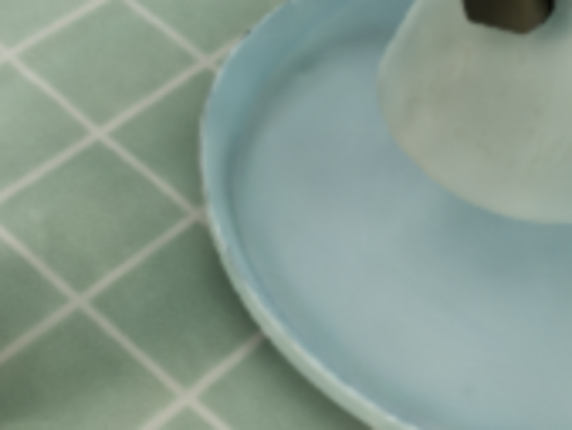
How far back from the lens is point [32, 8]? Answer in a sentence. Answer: The depth is 43.7 centimeters.
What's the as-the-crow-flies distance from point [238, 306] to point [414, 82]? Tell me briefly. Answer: Best guess: 7.3 centimeters.
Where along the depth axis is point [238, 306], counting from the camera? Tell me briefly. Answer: 38.4 centimeters from the camera.
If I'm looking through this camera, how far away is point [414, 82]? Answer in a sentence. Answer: Its depth is about 37.0 centimeters.
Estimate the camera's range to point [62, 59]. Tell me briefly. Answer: About 42.7 centimeters.
